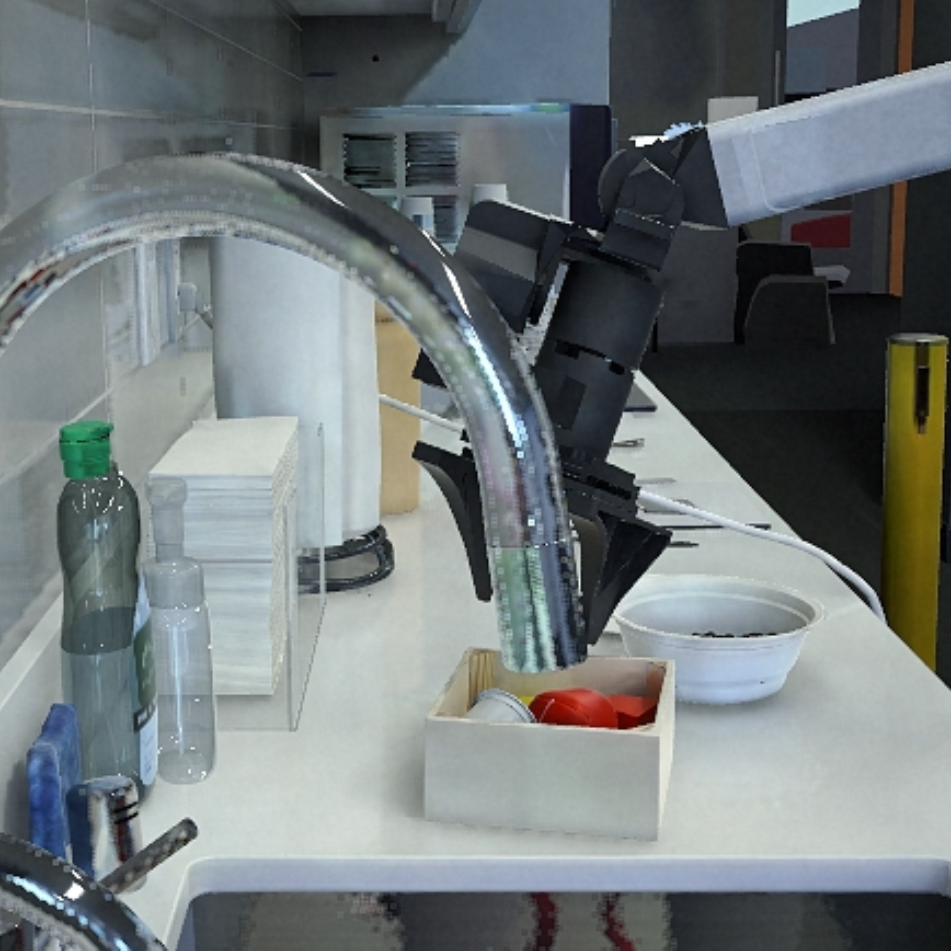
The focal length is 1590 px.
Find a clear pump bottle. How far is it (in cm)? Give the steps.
Pixel: (193, 724)
Edges: (181, 609), (188, 784)
Size in the image = √((188 − 181)² + (784 − 609)²) = 175 px
Actual size ≈ 10.6 cm
Distance = focal length × actual size / size in the image = 1590 × 10.6 / 175 = 96.3 cm
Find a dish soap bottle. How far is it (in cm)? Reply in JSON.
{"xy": [86, 537], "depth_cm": 89.0}
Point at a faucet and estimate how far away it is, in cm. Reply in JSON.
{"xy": [443, 316], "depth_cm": 48.5}
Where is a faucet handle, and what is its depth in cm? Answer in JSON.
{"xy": [172, 842], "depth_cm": 65.6}
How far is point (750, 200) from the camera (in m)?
0.860
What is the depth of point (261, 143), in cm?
243.1
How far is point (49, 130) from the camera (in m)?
1.005
